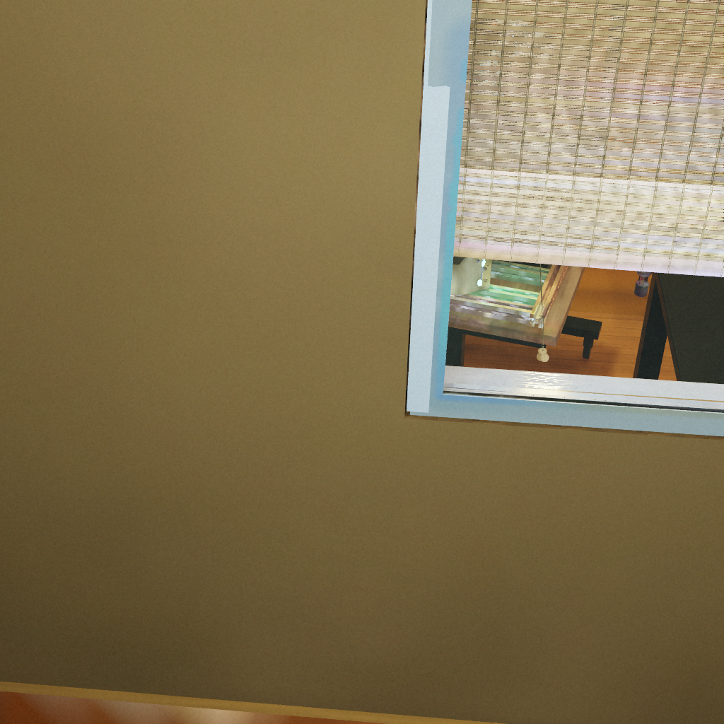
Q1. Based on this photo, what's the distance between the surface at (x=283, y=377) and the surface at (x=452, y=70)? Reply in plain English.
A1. roughly 0.74 m

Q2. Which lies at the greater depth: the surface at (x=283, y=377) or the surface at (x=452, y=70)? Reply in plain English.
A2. The surface at (x=283, y=377).

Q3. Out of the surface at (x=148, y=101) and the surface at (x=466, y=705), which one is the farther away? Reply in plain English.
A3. I'd go with the surface at (x=466, y=705).

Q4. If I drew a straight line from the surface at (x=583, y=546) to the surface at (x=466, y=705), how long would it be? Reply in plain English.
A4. They're about 0.62 m apart.

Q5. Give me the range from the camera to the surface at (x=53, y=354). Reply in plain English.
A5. It's about 2.49 m away.

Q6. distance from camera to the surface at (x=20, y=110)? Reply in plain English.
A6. That's 2.17 m.

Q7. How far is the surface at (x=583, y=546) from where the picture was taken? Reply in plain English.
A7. I'd estimate 2.68 m.

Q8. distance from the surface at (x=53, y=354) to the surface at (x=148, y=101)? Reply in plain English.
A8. Just about 0.62 m.

